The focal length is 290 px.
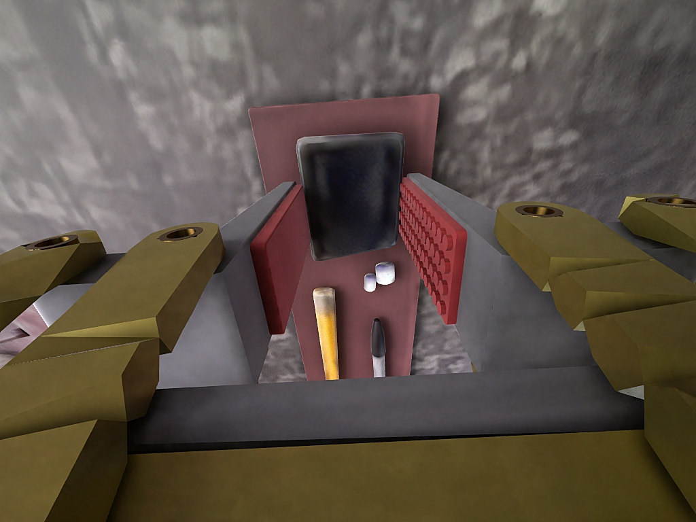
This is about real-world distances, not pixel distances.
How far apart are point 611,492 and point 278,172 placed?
11.8 centimetres

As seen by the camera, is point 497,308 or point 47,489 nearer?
point 47,489

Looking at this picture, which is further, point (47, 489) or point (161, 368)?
point (161, 368)

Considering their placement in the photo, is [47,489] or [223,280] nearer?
[47,489]

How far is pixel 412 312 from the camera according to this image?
0.16 meters

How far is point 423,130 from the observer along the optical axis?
10.7 cm

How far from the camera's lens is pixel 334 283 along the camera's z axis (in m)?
0.15

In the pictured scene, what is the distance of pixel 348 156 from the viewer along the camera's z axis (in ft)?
0.31

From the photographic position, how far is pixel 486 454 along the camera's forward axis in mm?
17

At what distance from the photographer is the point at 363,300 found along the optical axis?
0.502ft

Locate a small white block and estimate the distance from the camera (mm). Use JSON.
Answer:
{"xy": [385, 276], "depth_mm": 137}

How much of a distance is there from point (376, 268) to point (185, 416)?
0.390ft

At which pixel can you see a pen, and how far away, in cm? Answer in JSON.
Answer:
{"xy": [377, 338], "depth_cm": 15.8}

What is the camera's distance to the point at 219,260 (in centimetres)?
4.2

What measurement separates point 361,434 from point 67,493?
0.050ft

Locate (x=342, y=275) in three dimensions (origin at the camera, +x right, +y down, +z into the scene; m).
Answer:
(-0.003, 0.007, 0.144)

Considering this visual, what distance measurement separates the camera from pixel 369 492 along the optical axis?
1.6cm

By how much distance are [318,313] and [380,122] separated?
0.305ft

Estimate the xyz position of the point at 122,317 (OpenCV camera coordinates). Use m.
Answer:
(-0.019, 0.005, 0.024)
